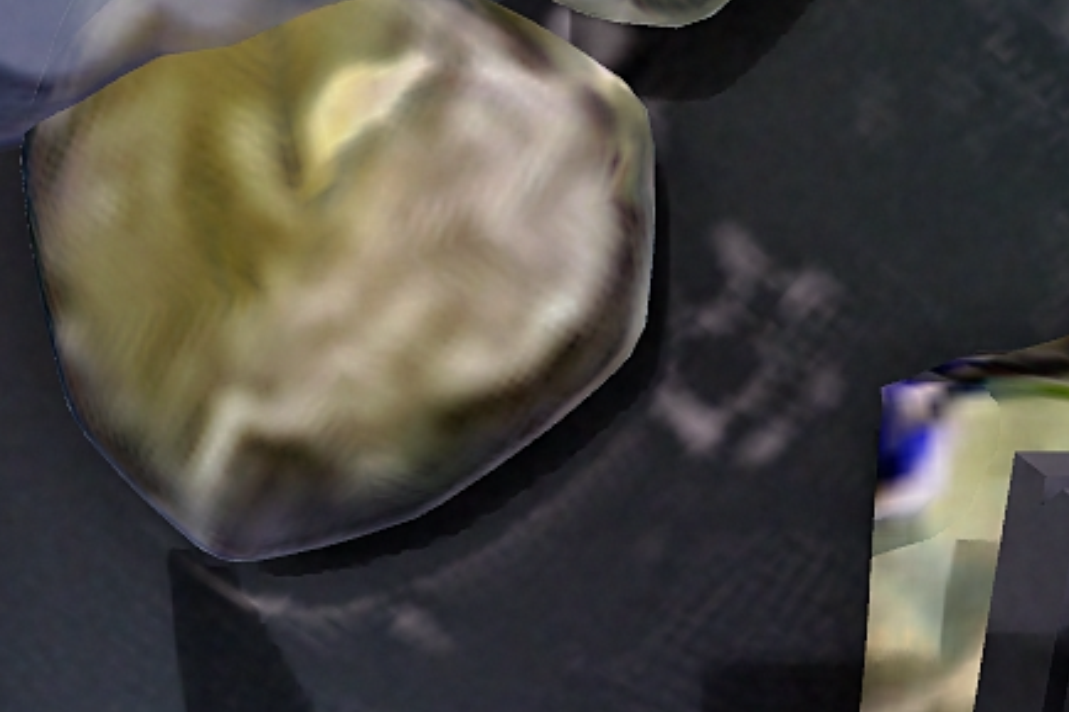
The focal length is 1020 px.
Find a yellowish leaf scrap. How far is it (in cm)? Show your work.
Position in the image: (203, 215)
Edge pixels: (54, 359), (654, 175)
Size in pixels = √((654 - 54)² + (359 - 175)²) = 628 px
True size ≈ 5.1 cm
Depth = focal length · true size / size in pixels = 1020 · 5.1 / 628 = 8.3 cm
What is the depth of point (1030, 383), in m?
0.088
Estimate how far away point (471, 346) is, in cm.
8.4
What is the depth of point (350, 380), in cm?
8.4
